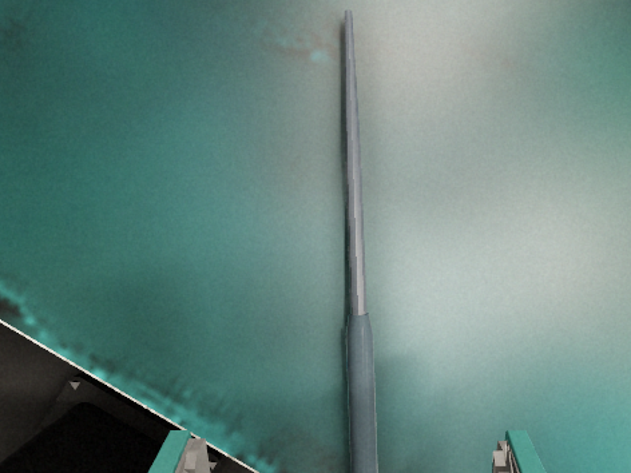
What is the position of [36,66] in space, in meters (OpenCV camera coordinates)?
(-0.073, -0.045, 0.150)

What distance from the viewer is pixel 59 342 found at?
0.153 meters

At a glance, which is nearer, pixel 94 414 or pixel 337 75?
pixel 337 75

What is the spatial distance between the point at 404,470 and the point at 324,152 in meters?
0.094

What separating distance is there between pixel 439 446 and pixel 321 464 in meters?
0.034

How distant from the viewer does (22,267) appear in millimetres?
153

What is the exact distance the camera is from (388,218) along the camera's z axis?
0.492 feet

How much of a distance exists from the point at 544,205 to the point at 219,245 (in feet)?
0.302

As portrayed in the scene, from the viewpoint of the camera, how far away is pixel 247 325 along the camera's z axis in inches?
5.99

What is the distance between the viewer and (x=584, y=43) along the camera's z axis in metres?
0.147

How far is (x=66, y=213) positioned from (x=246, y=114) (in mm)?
55

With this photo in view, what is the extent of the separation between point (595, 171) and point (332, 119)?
7.6cm

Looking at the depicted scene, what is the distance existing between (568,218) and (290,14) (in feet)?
0.314

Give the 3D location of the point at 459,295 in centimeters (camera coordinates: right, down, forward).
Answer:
(4.1, 1.7, 15.1)

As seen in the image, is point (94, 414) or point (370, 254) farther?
point (94, 414)

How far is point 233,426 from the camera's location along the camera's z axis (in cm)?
15.4

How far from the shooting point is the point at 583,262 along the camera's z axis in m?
0.150

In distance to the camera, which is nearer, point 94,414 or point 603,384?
point 603,384

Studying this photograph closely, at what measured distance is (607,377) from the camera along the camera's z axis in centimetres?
15.1

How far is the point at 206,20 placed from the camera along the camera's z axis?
14.9 centimetres

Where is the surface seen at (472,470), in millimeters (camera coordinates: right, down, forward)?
(46, 69, 153)
